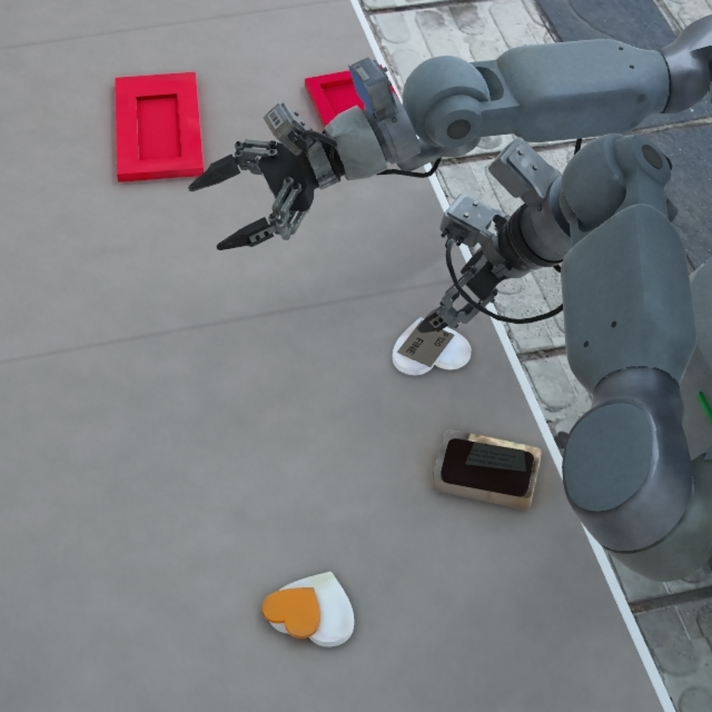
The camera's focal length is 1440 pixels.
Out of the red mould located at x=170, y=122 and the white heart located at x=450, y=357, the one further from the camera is the red mould.
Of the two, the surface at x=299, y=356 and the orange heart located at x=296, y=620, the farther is the surface at x=299, y=356.
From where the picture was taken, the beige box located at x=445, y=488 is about 151 centimeters away.
